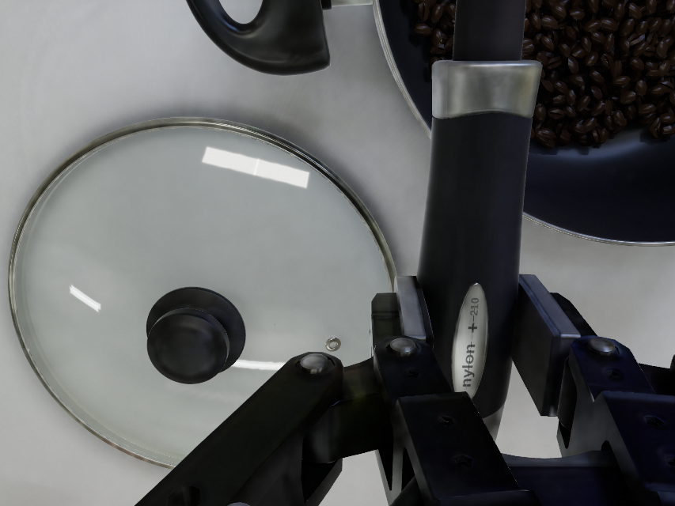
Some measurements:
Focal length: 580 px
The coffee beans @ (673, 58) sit 31.1 cm from the camera.
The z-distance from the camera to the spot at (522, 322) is 14.9 cm.
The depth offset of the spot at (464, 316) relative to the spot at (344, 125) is -19.4 cm.
